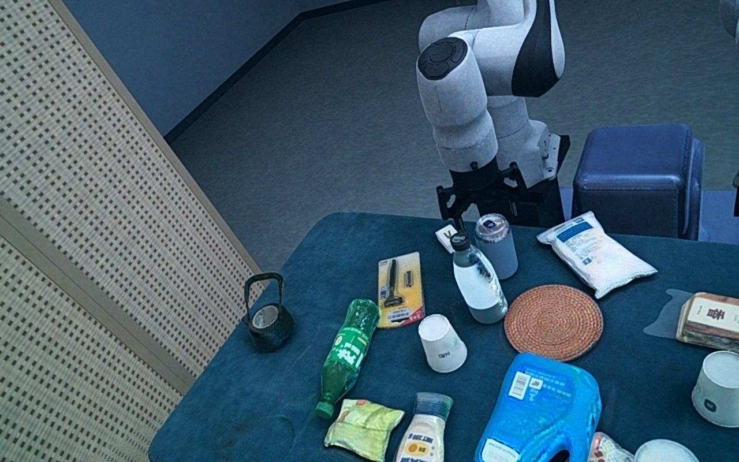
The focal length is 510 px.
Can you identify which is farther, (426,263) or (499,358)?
(426,263)

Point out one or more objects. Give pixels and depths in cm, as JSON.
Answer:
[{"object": "green soda bottle", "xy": [339, 361], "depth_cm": 89.0}, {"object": "blue detergent bottle", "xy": [517, 425], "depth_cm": 68.6}, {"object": "yellow snack packet", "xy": [369, 429], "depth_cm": 82.2}, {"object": "packaged food", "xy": [693, 320], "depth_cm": 74.1}, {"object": "round woven coaster", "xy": [563, 318], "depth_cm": 85.5}]

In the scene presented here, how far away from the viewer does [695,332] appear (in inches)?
28.86

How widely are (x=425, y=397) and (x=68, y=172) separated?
1.02 meters

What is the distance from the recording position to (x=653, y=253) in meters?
0.89

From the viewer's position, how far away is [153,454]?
97.6 cm

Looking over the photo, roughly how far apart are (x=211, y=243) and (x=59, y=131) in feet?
1.86

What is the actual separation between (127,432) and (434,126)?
112.3 centimetres

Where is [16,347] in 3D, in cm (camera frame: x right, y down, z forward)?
(-74.7, 24.7, 107.6)

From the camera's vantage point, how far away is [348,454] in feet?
2.71

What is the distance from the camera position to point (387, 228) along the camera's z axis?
1211 millimetres

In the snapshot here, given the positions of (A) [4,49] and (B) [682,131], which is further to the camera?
(A) [4,49]

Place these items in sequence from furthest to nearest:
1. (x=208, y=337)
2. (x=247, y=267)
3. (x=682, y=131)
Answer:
(x=247, y=267) → (x=208, y=337) → (x=682, y=131)

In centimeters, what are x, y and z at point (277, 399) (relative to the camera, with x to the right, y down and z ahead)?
(-17.4, 31.8, 96.2)

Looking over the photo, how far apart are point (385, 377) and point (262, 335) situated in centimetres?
28.0

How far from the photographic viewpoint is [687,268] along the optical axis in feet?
2.77

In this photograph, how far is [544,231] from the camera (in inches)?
40.23

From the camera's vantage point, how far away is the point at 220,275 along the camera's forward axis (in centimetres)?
169.5
